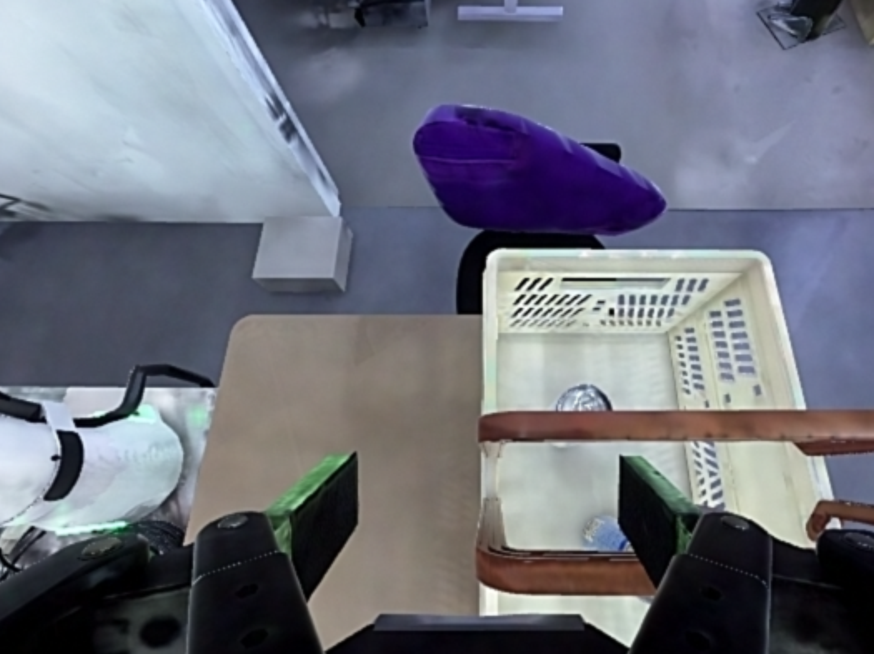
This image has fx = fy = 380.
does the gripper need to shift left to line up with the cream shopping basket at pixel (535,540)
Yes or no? No
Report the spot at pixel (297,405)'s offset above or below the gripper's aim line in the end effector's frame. 54mm down
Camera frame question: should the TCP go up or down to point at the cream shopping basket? Down
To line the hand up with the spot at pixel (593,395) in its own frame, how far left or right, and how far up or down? 95mm right; 16mm down
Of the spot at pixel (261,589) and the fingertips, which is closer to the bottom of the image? The spot at pixel (261,589)
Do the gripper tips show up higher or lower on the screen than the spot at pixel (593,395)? Lower
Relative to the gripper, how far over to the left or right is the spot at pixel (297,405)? 252mm left
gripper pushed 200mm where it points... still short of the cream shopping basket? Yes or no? Yes
